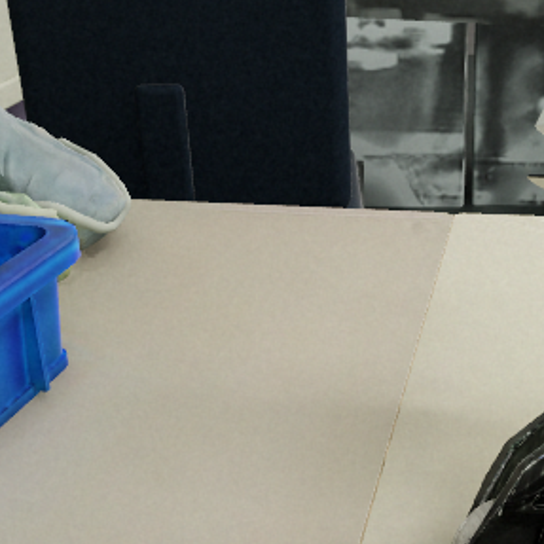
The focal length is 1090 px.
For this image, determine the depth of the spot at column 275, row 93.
1.36m

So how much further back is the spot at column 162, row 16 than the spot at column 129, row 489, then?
0.94m

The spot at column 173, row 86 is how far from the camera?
1.35m

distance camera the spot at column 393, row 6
1.95m

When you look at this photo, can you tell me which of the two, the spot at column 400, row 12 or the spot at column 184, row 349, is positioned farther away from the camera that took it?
the spot at column 400, row 12

